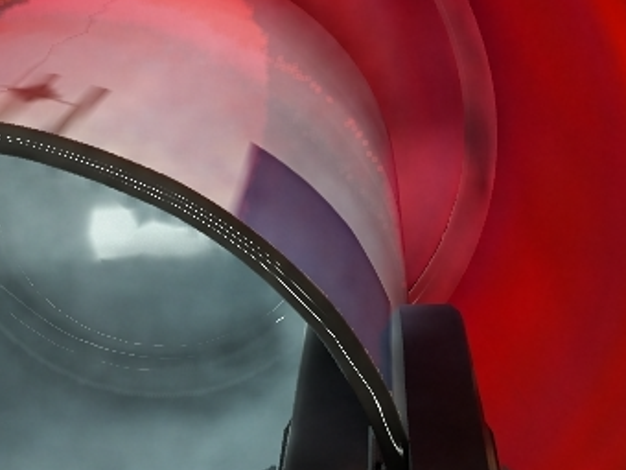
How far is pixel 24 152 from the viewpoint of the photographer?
8.6cm

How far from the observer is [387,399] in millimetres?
93

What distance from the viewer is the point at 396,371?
0.100 m

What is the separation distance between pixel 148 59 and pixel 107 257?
76 mm

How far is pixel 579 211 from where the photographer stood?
0.171m

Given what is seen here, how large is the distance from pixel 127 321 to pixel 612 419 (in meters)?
0.074

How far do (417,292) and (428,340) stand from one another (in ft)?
0.326

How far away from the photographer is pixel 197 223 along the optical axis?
88mm

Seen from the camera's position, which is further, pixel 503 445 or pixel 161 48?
pixel 503 445

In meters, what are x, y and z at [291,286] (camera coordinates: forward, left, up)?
(0.089, 0.002, -0.004)

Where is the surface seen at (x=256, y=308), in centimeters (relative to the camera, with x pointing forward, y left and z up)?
(18.5, 0.9, -1.1)

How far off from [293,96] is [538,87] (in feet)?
0.199

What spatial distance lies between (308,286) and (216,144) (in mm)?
16

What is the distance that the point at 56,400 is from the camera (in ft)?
0.591

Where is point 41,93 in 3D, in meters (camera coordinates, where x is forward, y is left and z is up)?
(0.095, 0.021, 0.011)

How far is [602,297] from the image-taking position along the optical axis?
0.165 metres

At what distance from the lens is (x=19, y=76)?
98 millimetres

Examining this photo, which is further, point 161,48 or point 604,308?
point 604,308

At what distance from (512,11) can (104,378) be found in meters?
0.082

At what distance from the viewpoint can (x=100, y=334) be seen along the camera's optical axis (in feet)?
0.617
